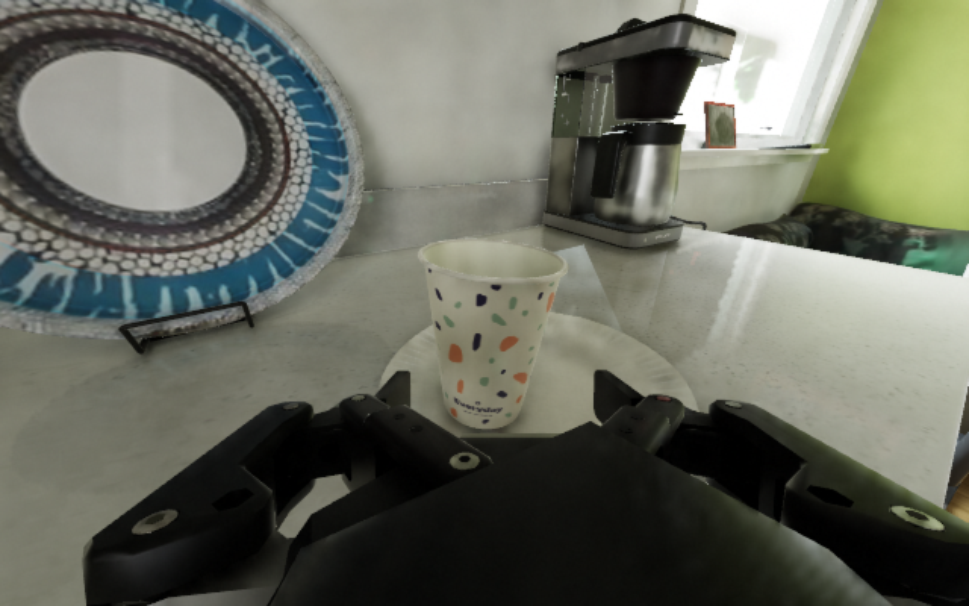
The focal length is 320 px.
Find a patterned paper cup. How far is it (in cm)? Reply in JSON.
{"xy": [497, 291], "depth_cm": 16.0}
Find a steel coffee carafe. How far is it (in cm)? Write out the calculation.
Location: (624, 153)
Opposite edges: (593, 166), (678, 177)
Apparent span = √((678 − 593)² + (177 − 166)²) = 86 px
Actual span ≈ 16.0 cm
Depth = focal length × actual span / apparent span = 320 × 16.0 / 86 = 59.5 cm
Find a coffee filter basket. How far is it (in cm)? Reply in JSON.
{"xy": [653, 93], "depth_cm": 53.4}
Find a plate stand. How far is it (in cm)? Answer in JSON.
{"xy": [129, 338], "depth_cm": 28.4}
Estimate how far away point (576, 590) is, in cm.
1.8
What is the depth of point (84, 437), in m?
0.216
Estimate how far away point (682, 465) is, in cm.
10.0
